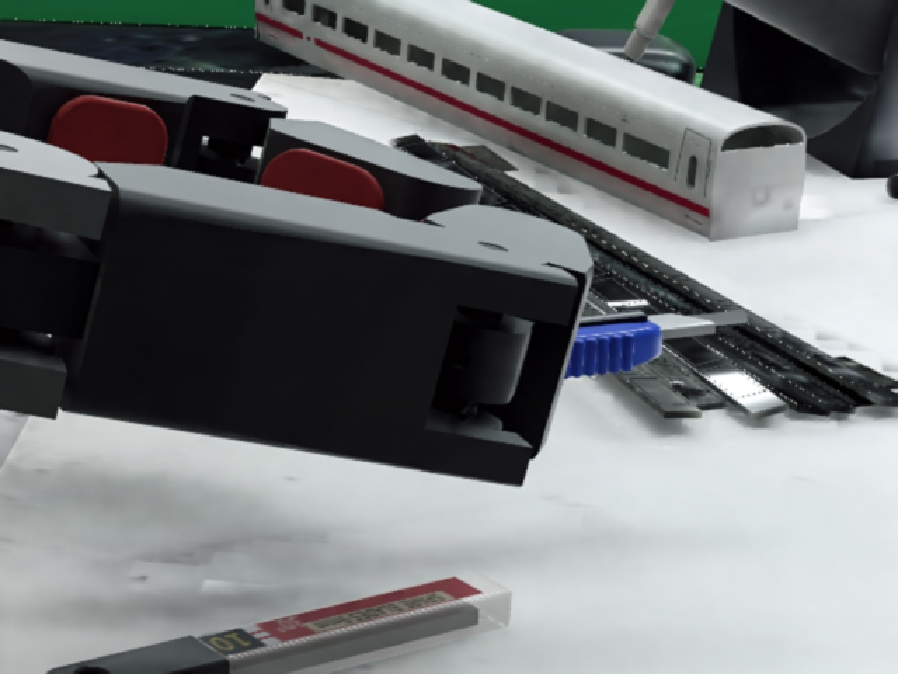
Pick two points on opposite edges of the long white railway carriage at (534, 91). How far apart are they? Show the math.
Real size ≈ 4.4 cm
Opposite edges: (512, 151), (556, 33)
Size in pixels = √((556 − 512)² + (151 − 33)²) = 126 px
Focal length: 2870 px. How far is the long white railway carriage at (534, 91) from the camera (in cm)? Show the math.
Distance = focal length × real size / size in pixels = 2870 × 4.4 / 126 = 100.2 cm
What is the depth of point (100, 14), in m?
1.213
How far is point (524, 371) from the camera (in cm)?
54.9
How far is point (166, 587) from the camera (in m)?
0.602
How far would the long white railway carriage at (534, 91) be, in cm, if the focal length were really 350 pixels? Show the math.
Distance = focal length × real size / size in pixels = 350 × 4.4 / 126 = 12.2 cm
